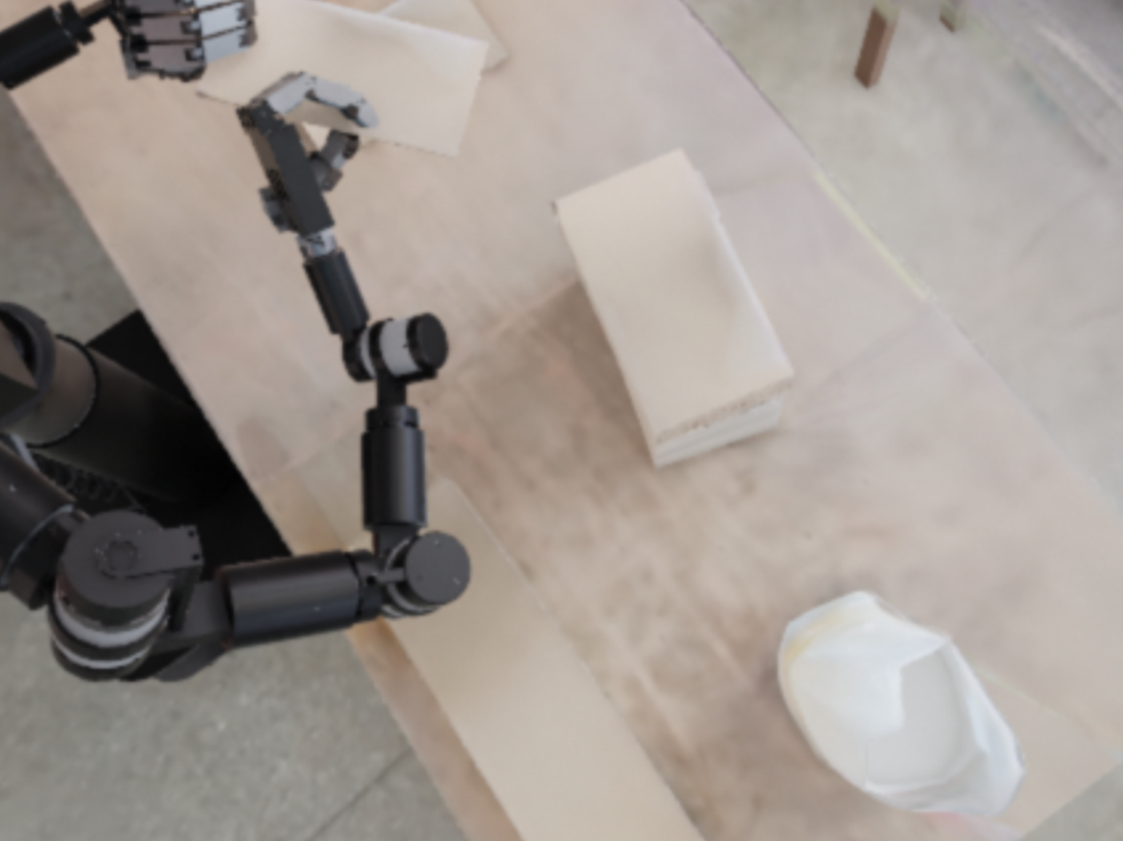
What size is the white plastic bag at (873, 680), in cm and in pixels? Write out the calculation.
Real span ≈ 29.8 cm
Opposite edges: (824, 605), (961, 814)
Span in pixels = sqrt((961 - 824)^2 + (814 - 605)^2) = 250 px
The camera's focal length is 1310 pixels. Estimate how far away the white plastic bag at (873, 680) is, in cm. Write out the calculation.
Depth = focal length * real span / span in pixels = 1310 * 29.8 / 250 = 156.2 cm
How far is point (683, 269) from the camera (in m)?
1.56
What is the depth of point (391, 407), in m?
1.46
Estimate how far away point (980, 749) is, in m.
1.48
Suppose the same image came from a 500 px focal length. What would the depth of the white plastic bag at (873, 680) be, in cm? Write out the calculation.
Depth = focal length * real span / span in pixels = 500 * 29.8 / 250 = 59.6 cm
